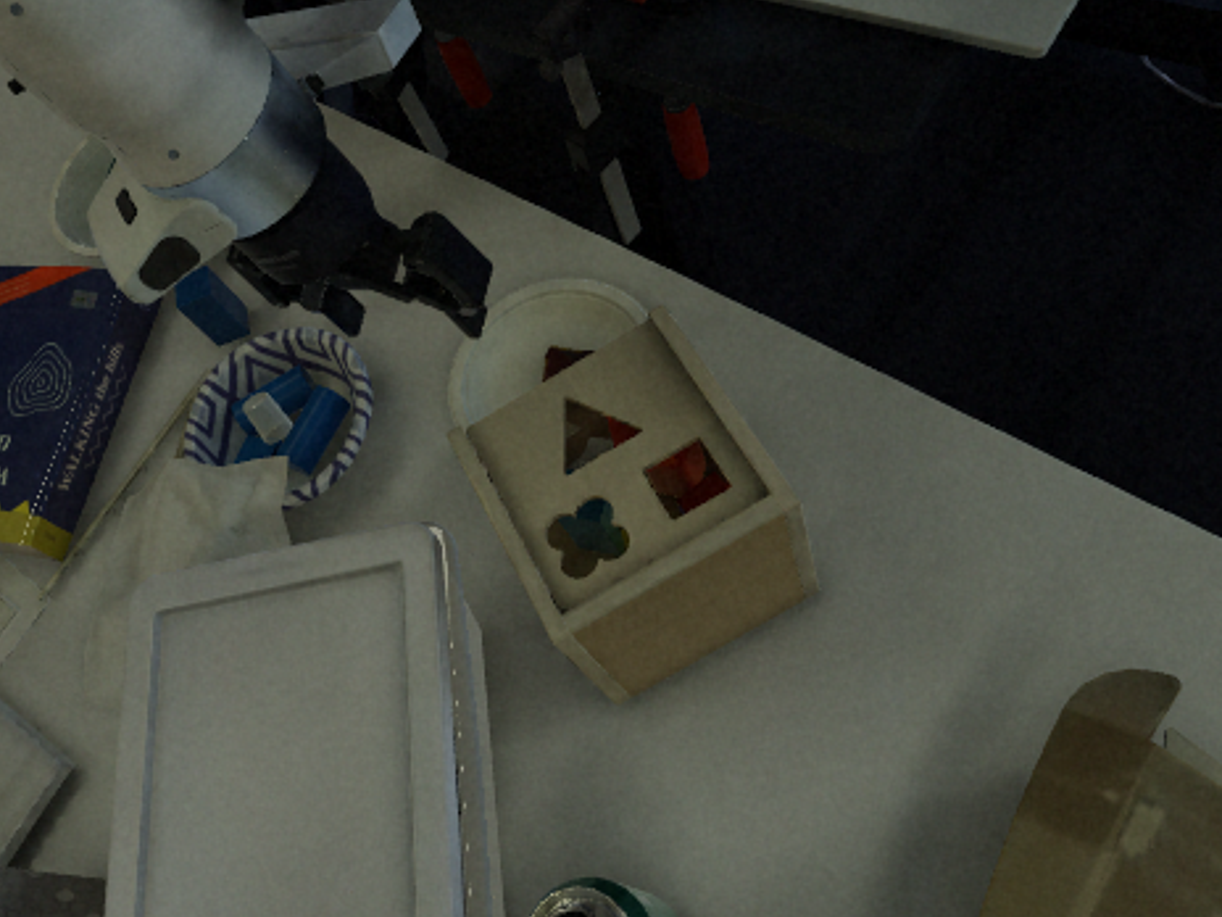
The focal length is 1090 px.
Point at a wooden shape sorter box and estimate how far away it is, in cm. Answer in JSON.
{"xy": [670, 596], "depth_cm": 55.8}
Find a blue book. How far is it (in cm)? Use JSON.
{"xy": [38, 343], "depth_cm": 89.1}
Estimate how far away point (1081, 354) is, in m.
1.422
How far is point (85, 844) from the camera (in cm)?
74.4
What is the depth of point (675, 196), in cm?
95.5
